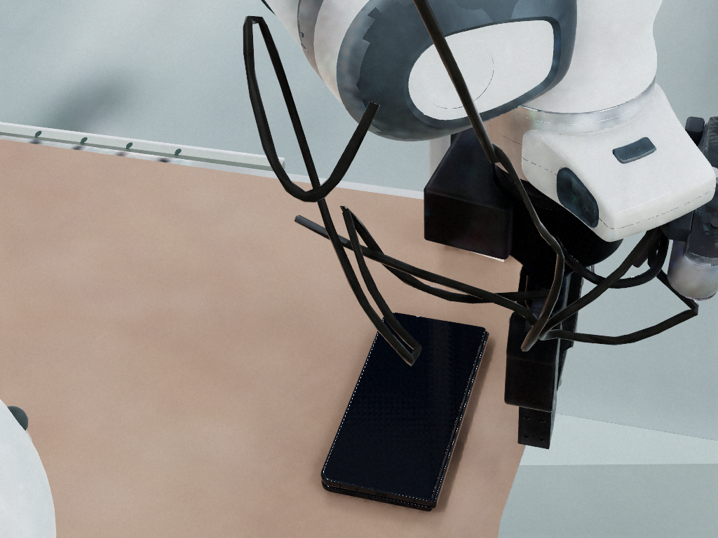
| distance from camera to the black phone at pixel (x=390, y=432) | 33.6 inches |
| the spot at (x=177, y=384) depth from viewpoint | 35.8 inches |
| range to the spot at (x=557, y=265) | 22.4 inches |
| the spot at (x=542, y=98) camera range | 25.3 inches |
| viewer distance to the spot at (x=322, y=50) | 23.3 inches |
| the spot at (x=542, y=220) vs the spot at (x=333, y=529) farther | The spot at (x=333, y=529) |
| the black phone at pixel (x=390, y=432)–the spot at (x=542, y=220) distance | 8.4 inches |
| the spot at (x=446, y=239) range from camera | 28.8 inches |
